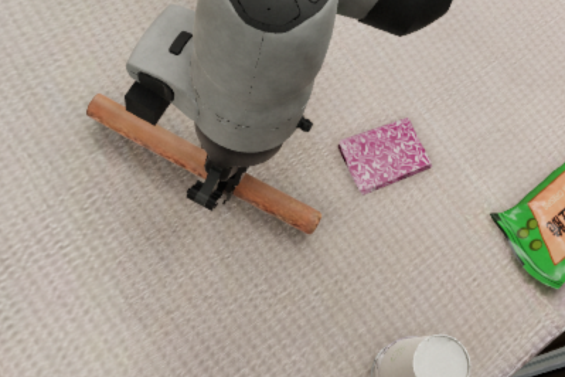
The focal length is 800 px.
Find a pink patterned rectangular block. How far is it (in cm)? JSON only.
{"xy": [370, 160], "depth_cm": 84.1}
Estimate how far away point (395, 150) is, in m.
0.851
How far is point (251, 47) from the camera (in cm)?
47.0
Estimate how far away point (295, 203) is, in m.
0.768
